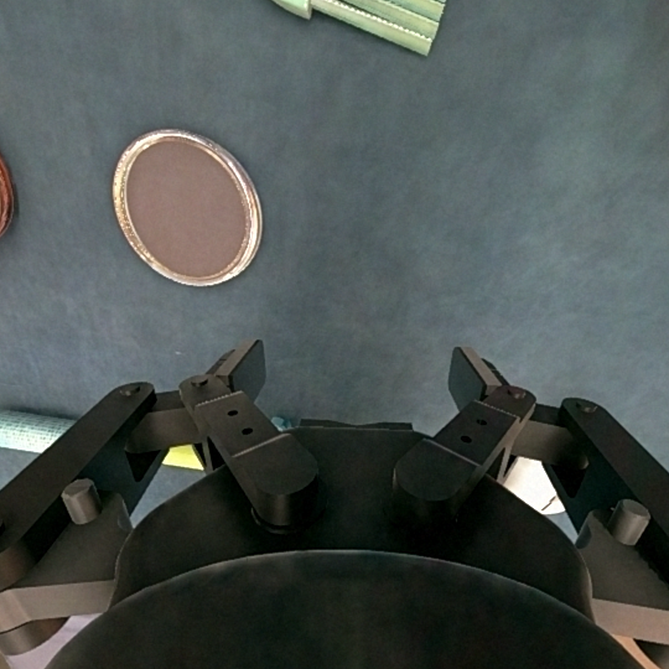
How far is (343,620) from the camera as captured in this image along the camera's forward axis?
0.84 inches

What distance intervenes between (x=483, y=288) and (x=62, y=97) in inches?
10.37

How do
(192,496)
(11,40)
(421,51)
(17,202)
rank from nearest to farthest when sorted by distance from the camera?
(192,496), (421,51), (11,40), (17,202)

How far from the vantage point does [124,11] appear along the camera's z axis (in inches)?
7.08

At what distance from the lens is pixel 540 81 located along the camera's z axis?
168mm

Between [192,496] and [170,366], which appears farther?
[170,366]

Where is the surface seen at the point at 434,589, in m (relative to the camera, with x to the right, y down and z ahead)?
(0.008, 0.020, 0.023)

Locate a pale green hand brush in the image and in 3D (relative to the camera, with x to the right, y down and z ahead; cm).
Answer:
(406, 30), at (3.6, -14.4, 16.4)

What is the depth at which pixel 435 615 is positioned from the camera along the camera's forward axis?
0.02m

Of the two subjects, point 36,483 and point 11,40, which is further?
point 11,40

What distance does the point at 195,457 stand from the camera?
25.4cm

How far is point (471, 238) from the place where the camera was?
197 millimetres

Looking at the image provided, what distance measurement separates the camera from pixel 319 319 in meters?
0.23

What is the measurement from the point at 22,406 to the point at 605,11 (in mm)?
455

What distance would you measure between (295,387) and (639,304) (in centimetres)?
24.0

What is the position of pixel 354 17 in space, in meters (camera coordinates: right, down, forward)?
(0.011, -0.148, 0.164)

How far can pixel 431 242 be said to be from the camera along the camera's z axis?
200 millimetres
